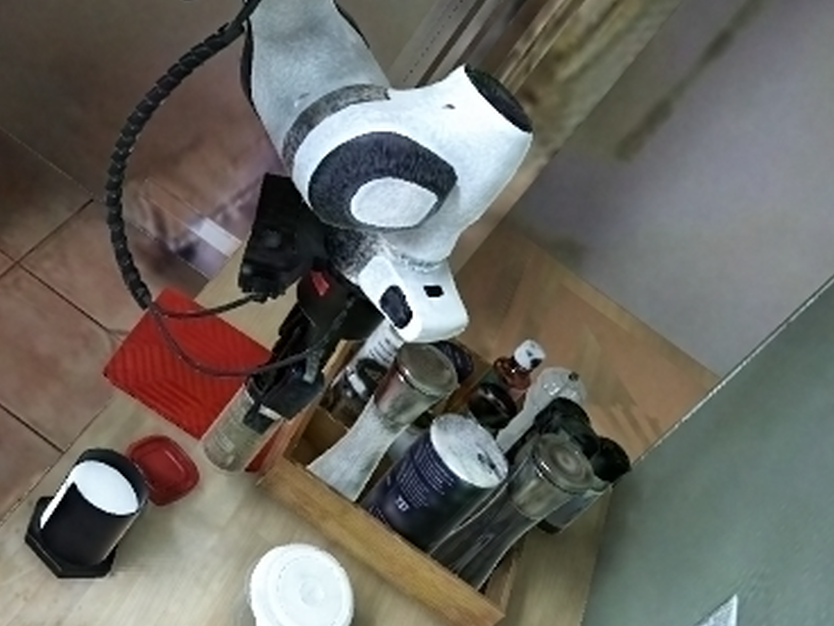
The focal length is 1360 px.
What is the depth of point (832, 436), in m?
1.175
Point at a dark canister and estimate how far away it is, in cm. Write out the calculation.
Pixel: (422, 472)
Edge pixels: (394, 530), (486, 431)
Span in the image = sqrt((486 - 394)^2 + (530 - 431)^2) = 135 px
Actual span ≈ 13.1 cm
Depth = focal length * actual span / span in the image = 1360 * 13.1 / 135 = 132.0 cm
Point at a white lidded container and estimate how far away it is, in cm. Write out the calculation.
Pixel: (300, 599)
Edge pixels: (251, 599), (353, 599)
Span in the image = 353 - 251 = 102 px
Actual span ≈ 9.0 cm
Depth = focal length * actual span / span in the image = 1360 * 9.0 / 102 = 120.0 cm
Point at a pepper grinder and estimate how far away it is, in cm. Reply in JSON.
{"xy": [508, 511], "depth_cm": 128.0}
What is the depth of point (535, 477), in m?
1.246
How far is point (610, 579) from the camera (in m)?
1.435
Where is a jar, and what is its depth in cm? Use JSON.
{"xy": [230, 452], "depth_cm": 119.2}
